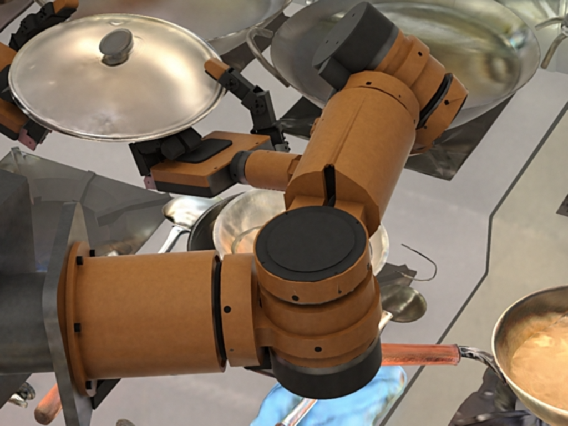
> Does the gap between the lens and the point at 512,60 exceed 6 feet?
Yes.
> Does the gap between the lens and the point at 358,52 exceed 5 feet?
Yes.
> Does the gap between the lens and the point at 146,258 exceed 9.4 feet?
No.
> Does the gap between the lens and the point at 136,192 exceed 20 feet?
No.
